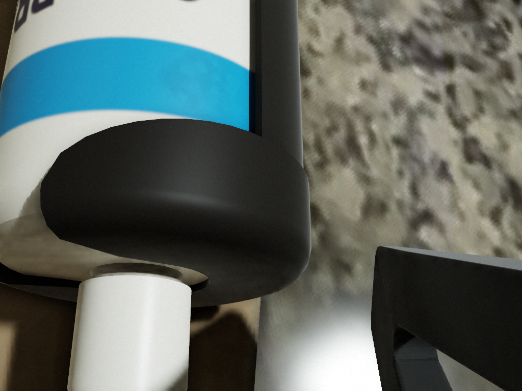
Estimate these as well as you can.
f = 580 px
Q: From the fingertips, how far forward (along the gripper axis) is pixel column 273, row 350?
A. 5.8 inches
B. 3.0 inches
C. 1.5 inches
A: C
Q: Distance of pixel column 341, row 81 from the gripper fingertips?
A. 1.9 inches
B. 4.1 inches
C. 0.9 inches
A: B
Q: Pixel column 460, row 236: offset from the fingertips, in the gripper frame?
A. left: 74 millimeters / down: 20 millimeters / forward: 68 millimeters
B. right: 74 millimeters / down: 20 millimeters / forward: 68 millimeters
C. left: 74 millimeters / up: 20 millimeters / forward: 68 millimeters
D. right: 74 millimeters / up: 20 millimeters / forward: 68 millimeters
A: B
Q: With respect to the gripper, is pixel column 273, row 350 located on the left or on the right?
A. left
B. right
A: B
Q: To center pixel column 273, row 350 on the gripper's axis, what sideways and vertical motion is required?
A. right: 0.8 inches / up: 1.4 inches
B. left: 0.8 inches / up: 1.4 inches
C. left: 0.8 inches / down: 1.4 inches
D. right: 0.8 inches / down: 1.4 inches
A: D
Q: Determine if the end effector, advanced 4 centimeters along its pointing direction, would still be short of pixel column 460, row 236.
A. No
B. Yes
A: B
